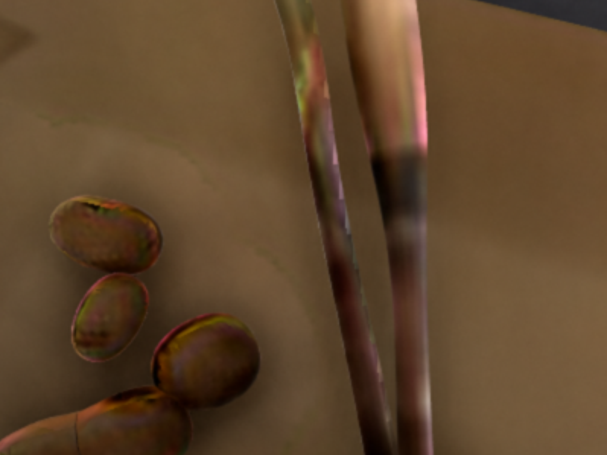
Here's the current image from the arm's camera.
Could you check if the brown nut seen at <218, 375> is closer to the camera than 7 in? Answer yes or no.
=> yes
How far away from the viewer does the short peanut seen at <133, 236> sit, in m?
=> 0.100 m
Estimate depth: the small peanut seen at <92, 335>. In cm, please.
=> 9.6 cm
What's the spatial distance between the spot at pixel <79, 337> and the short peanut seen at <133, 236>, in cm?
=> 1.9 cm
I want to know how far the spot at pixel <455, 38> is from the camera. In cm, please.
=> 13.7 cm
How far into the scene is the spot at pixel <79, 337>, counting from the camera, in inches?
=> 3.8 in
